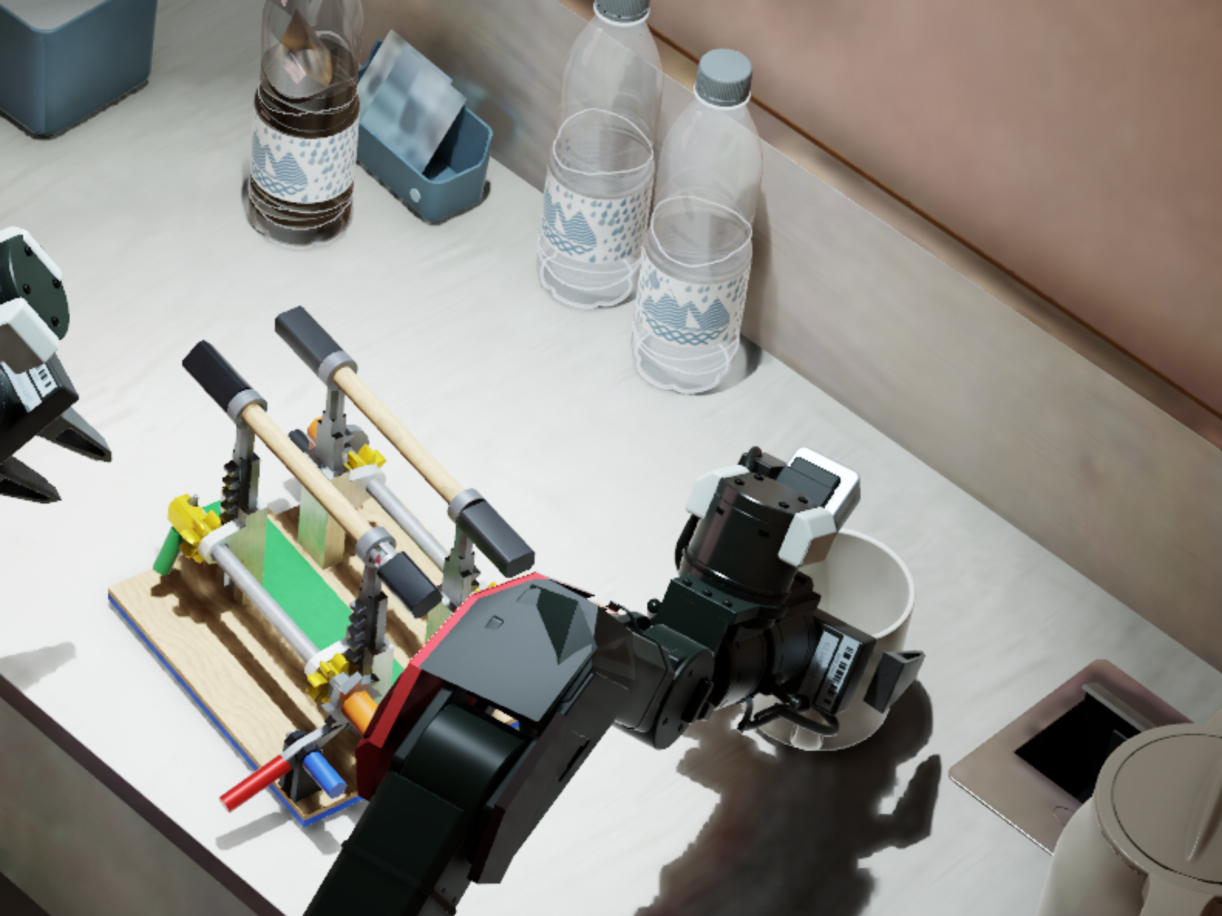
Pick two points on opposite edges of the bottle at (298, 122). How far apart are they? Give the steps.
True span ~ 6.3 cm
Edge pixels: (253, 120), (358, 126)
Apparent span = sqrt((358 - 253)**2 + (126 - 120)**2) = 105 px
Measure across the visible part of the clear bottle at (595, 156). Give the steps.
True span ~ 6.3 cm
Edge pixels: (550, 150), (654, 165)
Apparent span = sqrt((654 - 550)**2 + (165 - 150)**2) = 105 px
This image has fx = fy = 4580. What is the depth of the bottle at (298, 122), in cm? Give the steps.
Distance = focal length * true span / apparent span = 4580 * 6.3 / 105 = 274.8 cm
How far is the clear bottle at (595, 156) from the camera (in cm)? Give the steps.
Distance = focal length * true span / apparent span = 4580 * 6.3 / 105 = 274.8 cm
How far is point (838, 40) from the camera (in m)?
2.620
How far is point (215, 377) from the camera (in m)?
2.491
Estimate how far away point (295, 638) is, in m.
2.481
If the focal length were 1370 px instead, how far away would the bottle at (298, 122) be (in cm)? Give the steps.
Distance = focal length * true span / apparent span = 1370 * 6.3 / 105 = 82.2 cm
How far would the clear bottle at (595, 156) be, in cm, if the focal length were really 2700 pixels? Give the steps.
Distance = focal length * true span / apparent span = 2700 * 6.3 / 105 = 162.0 cm
